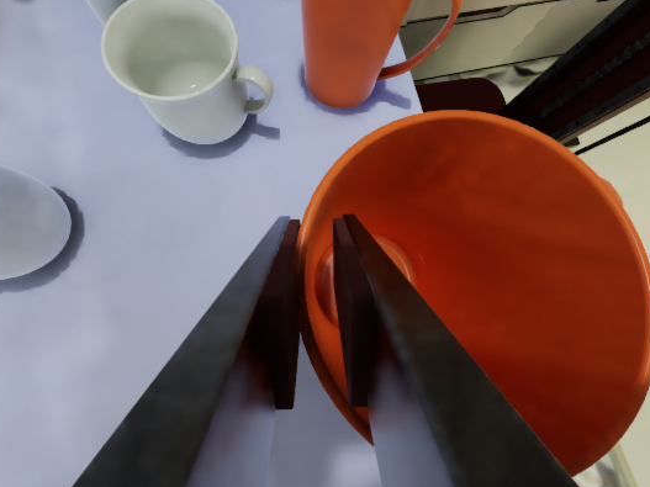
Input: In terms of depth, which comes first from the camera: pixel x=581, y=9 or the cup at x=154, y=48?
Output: The cup at x=154, y=48 is closer to the camera.
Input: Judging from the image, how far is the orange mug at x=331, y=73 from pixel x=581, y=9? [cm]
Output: 146 cm or so.
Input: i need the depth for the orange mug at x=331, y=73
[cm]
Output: Its depth is about 19 cm.
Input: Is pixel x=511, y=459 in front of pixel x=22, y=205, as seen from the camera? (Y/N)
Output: Y.
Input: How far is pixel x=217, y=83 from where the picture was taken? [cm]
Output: It's roughly 15 cm from the lens.
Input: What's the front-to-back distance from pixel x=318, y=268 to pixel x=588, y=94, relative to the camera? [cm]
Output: Roughly 31 cm farther from the camera.
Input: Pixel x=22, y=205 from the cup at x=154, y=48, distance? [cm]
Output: Roughly 14 cm.
